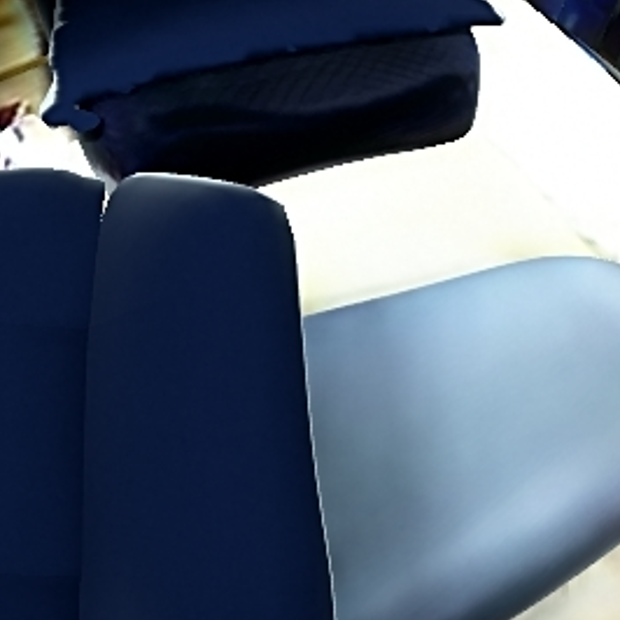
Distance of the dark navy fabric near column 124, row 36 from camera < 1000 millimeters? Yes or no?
yes
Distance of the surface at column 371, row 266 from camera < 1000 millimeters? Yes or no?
yes
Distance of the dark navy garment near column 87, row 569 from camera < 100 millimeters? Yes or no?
no
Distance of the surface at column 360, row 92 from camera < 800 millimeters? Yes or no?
yes
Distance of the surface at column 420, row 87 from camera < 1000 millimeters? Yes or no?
yes
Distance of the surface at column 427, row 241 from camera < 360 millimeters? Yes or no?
no
